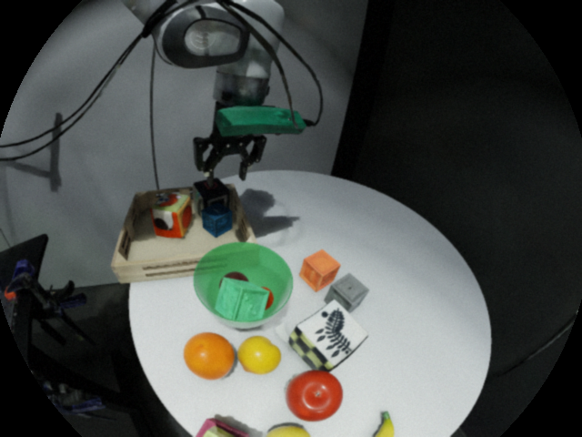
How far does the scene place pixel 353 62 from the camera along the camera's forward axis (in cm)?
85.3

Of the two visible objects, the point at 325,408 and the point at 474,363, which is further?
the point at 474,363

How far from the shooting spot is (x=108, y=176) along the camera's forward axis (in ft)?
2.174

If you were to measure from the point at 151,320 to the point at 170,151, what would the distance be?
0.732 meters

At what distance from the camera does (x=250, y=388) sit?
8.84 inches

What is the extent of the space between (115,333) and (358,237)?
4.257 ft

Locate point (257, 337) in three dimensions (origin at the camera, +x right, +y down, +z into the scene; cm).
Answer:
(-4.6, 16.6, 25.6)

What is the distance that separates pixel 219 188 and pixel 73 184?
2.726 ft

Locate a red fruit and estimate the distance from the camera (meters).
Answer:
[306, 391], 0.181 meters

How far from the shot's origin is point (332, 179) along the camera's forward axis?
0.893 meters

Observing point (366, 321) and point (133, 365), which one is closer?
point (366, 321)

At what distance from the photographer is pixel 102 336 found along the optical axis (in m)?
0.673

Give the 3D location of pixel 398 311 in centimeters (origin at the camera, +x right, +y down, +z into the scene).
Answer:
(23.0, 19.9, 37.3)

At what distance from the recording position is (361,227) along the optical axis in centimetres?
61.9

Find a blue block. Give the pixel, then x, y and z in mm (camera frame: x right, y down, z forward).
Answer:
(222, 218), at (-158, 1, 462)

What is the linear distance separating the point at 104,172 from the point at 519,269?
1755mm

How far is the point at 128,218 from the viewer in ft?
1.263

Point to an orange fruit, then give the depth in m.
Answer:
[217,360], 0.202 m

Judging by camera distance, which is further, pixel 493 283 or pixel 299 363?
pixel 493 283

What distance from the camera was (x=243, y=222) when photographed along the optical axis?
19.16 inches
